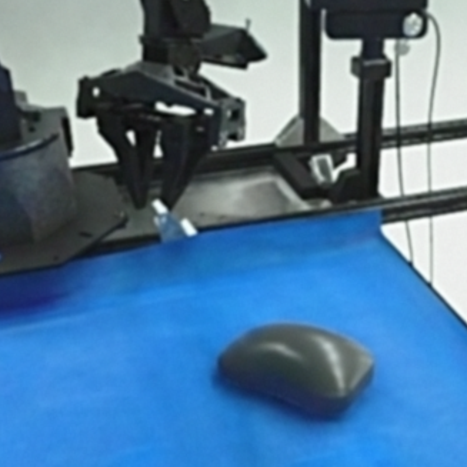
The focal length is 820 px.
How long is it, the mouse at pixel <253, 362>? [millimetres] -> 101
Does the mouse at pixel <253, 362> measure less than 120 millimetres from side to side? -> Yes
How far into the scene is the mouse at pixel <253, 362>, counting from the camera? [millimetres] -> 540
